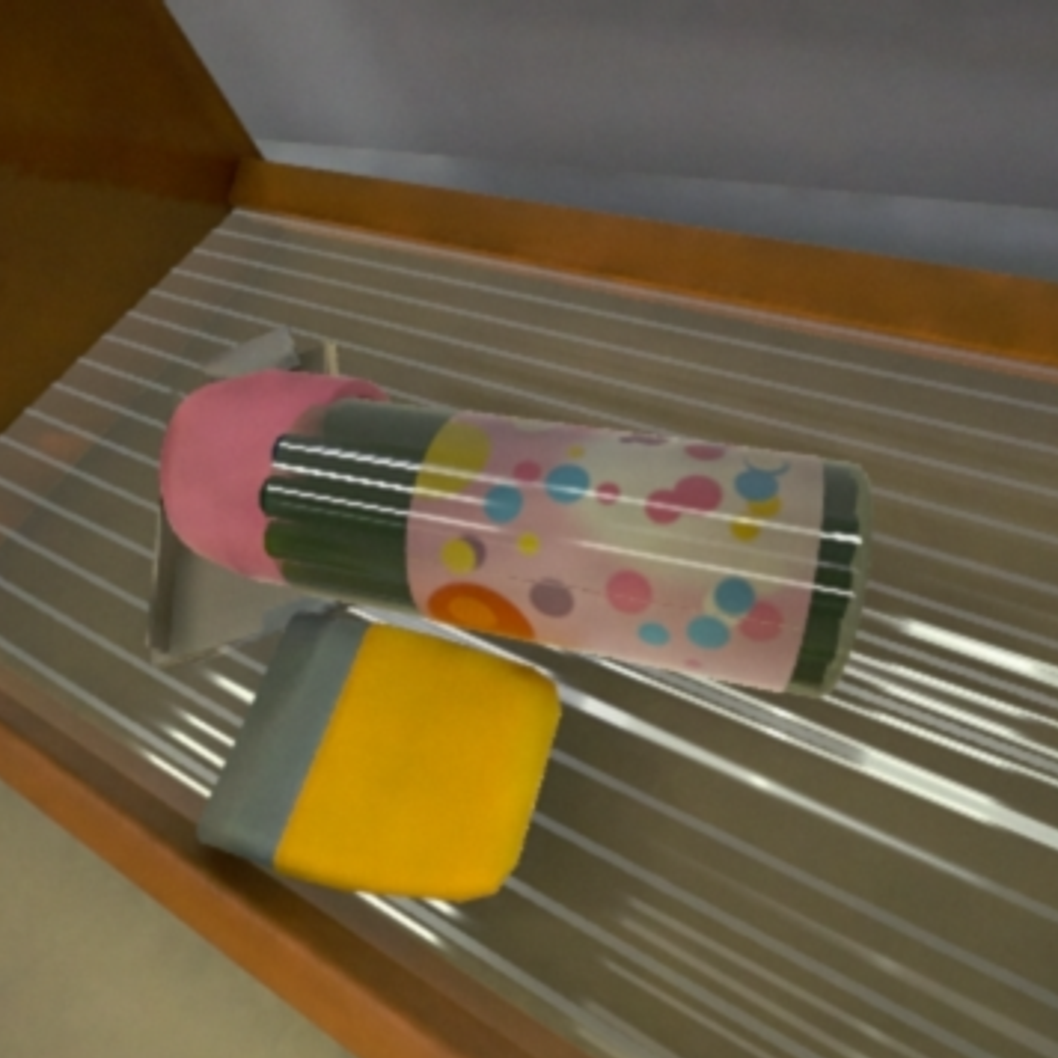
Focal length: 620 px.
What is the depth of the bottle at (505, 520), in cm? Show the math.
Real size ≈ 9.2 cm
Edge pixels: (267, 477), (867, 586)
Apparent size = √((867 - 267)² + (586 - 477)²) = 610 px
Depth = focal length × real size / apparent size = 620 × 9.2 / 610 = 9.4 cm
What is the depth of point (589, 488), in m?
0.09
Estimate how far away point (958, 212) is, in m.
0.19
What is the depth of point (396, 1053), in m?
0.09
